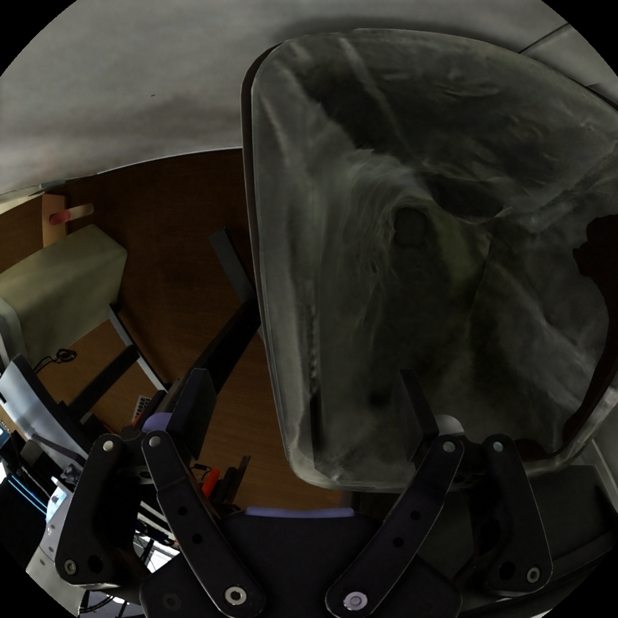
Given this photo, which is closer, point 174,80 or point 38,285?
point 174,80

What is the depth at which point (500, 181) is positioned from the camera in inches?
7.79

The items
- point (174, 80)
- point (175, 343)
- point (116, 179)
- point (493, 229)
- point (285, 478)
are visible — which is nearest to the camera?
point (174, 80)

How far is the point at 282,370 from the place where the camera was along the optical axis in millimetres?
184

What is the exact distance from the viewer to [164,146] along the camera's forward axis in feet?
1.786

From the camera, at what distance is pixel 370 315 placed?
38.0 centimetres

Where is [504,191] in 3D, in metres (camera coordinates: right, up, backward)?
(0.217, 0.130, -0.220)

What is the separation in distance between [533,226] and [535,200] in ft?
0.471

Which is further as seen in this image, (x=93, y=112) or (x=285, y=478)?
(x=285, y=478)

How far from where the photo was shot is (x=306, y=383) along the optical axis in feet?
0.608

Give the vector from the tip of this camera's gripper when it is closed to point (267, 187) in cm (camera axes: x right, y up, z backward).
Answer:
(-2.0, 9.4, -0.1)

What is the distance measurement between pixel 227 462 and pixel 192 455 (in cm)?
196.5

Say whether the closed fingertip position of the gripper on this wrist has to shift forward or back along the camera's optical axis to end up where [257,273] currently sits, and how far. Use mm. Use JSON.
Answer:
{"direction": "forward", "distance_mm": 33}

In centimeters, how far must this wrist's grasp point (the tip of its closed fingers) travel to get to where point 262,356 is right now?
101.0

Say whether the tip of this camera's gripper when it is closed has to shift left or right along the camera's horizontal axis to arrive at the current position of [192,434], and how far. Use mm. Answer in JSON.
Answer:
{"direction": "left", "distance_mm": 43}

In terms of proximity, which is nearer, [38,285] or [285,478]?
[38,285]

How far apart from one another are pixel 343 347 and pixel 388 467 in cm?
13.8

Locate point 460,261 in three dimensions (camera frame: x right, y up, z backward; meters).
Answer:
(0.325, 0.102, -0.503)

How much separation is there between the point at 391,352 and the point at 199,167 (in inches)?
33.25

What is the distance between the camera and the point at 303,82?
0.335ft

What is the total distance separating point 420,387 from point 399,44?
16.9 cm

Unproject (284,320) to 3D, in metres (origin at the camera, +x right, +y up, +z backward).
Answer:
(-0.015, -0.007, -0.166)

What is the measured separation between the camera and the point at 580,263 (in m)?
0.190

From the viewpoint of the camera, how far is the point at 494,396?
0.272 metres

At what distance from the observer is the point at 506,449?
0.064 m

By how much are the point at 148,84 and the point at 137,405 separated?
104.7 centimetres

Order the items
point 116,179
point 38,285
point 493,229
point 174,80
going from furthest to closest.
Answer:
point 116,179 > point 38,285 > point 493,229 > point 174,80
